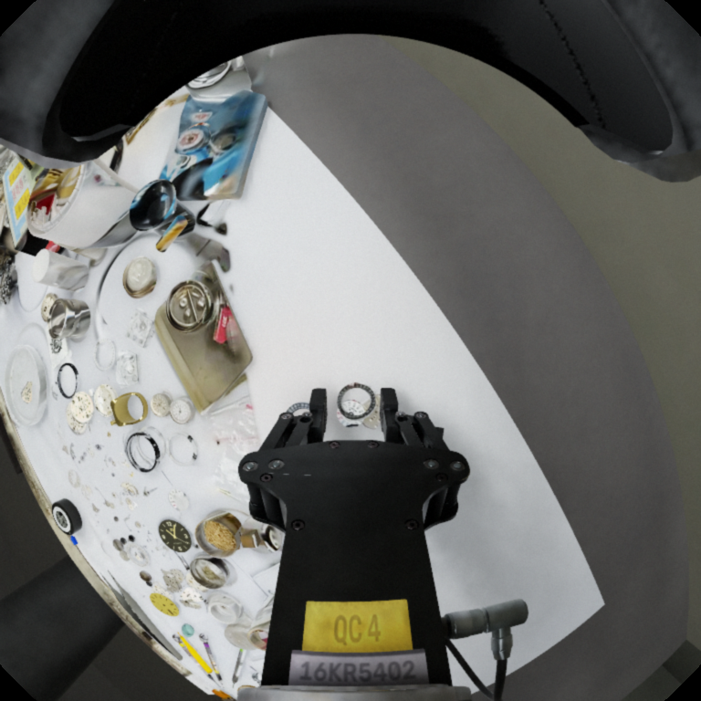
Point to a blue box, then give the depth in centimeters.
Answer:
[224,158], 19.5 centimeters

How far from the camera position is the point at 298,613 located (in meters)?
0.06

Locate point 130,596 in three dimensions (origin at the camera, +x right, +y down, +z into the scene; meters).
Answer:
(-0.206, 0.230, 0.191)

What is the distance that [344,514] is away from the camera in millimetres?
96

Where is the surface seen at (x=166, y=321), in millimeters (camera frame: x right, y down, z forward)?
(-125, -20, 196)

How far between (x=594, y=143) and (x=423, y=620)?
92 mm

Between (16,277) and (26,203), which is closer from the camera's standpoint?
(26,203)

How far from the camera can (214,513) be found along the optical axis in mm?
190

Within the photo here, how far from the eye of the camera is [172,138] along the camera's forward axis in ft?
0.65

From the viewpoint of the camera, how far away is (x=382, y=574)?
7.4 centimetres

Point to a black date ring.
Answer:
(364, 416)

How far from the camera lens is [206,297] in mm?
190

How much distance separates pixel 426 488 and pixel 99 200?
23.2cm

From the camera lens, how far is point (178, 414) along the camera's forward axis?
0.19 metres

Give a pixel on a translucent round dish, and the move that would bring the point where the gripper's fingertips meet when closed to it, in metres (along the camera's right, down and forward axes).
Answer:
(21, 364), offset (-0.321, -0.017, 0.017)

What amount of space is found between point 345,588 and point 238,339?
0.521 feet

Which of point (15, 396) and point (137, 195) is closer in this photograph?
point (137, 195)

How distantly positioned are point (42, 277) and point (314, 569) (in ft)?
0.83

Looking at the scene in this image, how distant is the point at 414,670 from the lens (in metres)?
0.05

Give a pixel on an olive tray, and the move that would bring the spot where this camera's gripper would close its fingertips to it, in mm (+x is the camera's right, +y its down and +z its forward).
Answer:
(189, 322), offset (-106, -49, 10)
